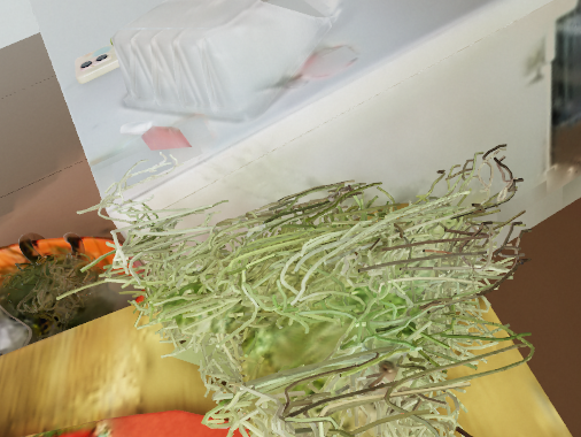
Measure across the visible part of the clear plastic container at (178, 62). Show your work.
Real span: about 22.2 cm
Opposite edges: (111, 41), (301, 63)
Span in the image = sqrt((301 - 111)^2 + (63 - 41)^2) = 191 px
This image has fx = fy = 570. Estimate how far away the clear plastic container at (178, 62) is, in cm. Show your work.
Distance from the camera = focal length * real span / span in the image = 570 * 22.2 / 191 = 66.3 cm
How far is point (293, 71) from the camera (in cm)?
66.6
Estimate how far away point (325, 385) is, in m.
0.26
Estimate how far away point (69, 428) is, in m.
0.37
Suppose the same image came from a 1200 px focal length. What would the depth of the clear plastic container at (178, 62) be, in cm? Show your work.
Distance from the camera = focal length * real span / span in the image = 1200 * 22.2 / 191 = 139.5 cm
